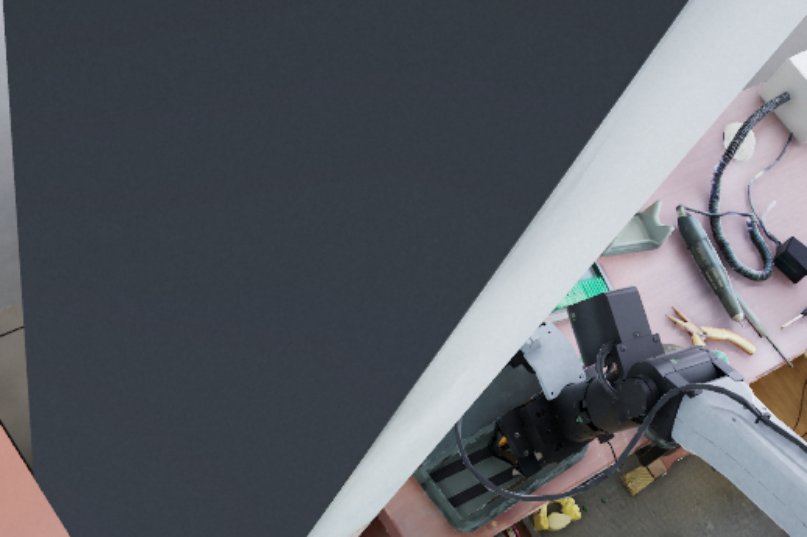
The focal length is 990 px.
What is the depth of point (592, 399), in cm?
92.5
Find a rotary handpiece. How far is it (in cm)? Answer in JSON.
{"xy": [698, 252], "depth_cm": 128.6}
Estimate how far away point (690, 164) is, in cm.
138.5
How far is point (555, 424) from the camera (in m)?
0.98
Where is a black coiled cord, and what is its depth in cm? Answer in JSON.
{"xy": [756, 276], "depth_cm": 131.8}
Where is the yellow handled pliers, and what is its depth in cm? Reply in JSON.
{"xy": [729, 335], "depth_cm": 126.1}
